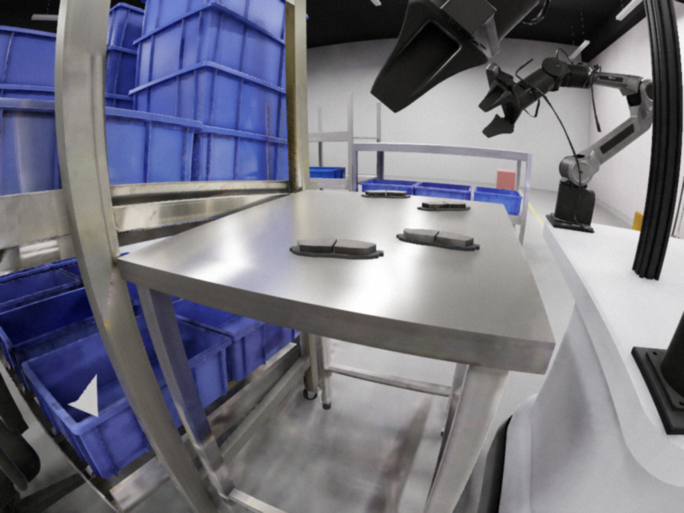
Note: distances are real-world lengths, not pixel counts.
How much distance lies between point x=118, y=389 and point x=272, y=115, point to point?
Approximately 37.0 in.

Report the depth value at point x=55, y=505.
Approximately 22.7 in.

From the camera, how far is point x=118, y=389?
Approximately 30.4 in.

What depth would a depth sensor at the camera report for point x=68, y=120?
Approximately 12.2 in.

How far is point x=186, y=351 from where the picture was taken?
Approximately 35.9 in.

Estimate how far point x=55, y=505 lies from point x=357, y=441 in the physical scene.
Approximately 42.8 in.

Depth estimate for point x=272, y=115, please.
Approximately 37.2 in.

